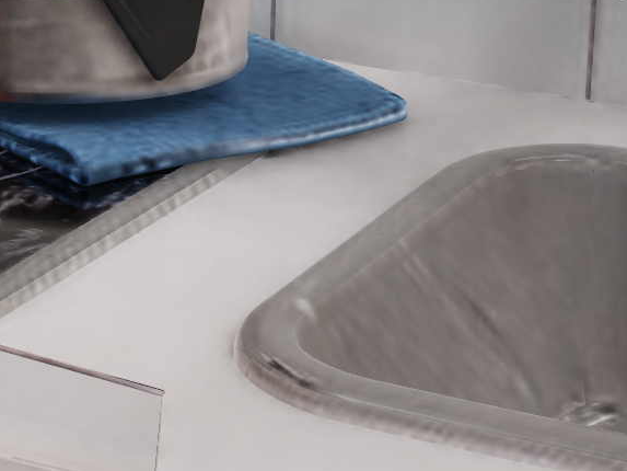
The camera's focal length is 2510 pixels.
In the actual world, the silver pot seen at (10, 13) is how far from the spot at (361, 468)? Give it in centimetres. Number only. Answer: 19.4
Given the silver pot seen at (10, 13) and the spot at (295, 38), return the one closer to the camera. Answer: silver pot seen at (10, 13)
In this photo, does the spot at (78, 59) lie less than 40 cm from the point the shot was taken from? Answer: no
Would the spot at (361, 468) be more than 36 cm from the camera in this shot? Answer: yes
How far away from the viewer does the spot at (89, 42) sit? Give it in centimetres. Number only. Answer: 63.0
Need the closer of the spot at (24, 146) and the spot at (328, 464) to the camera. Answer: spot at (328, 464)
camera to the spot at (543, 307) distance pls
Give it in centimetres. Number only. Answer: 65.7
